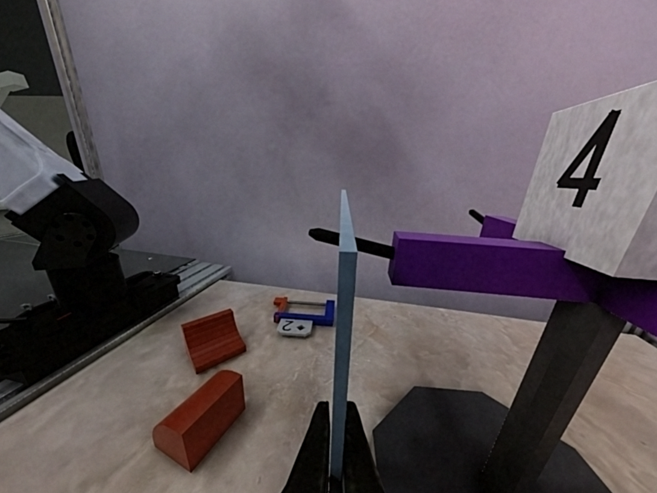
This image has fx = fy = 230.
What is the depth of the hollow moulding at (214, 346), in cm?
25.8
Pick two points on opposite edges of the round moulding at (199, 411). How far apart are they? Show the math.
True size ≈ 4.3 cm
Opposite edges: (185, 399), (224, 433)
Size in the image = √((224 − 185)² + (433 − 399)²) = 52 px
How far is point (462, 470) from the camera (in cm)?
16.5
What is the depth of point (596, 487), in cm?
16.0
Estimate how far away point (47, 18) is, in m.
0.40
